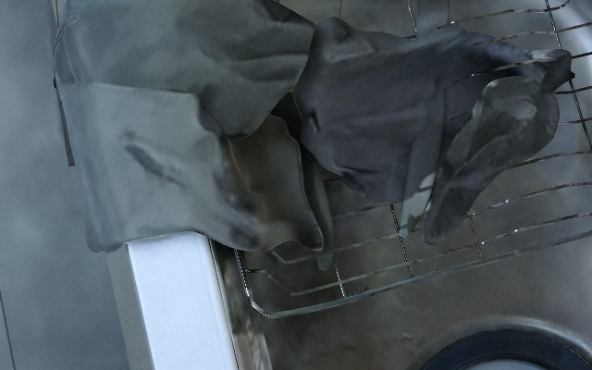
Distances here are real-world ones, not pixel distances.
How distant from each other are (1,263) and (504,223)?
2.623ft

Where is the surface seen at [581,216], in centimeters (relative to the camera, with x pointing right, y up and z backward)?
(23.1, -2.6, -192.5)

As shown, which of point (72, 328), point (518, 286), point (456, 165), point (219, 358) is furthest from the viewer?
point (72, 328)

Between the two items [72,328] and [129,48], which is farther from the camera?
[72,328]

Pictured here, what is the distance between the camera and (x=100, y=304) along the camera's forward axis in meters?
2.55

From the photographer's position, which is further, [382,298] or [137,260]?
[382,298]

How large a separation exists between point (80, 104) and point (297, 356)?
29.0cm

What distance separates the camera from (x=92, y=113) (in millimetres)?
1709

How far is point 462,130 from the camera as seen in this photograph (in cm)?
179.4

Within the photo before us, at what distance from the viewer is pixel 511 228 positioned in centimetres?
192.1

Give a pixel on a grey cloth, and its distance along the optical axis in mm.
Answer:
(340, 86), 1803 mm

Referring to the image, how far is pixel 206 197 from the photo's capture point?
169.4cm

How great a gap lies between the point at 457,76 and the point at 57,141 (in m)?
0.84

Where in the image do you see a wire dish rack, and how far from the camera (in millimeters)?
[465, 265], 1716 millimeters

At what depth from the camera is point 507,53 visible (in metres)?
1.87

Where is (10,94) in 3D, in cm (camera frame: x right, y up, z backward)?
(-31.3, 9.9, -260.9)

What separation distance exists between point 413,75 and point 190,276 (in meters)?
0.27

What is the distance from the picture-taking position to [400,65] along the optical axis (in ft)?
6.01

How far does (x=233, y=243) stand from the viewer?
1692mm
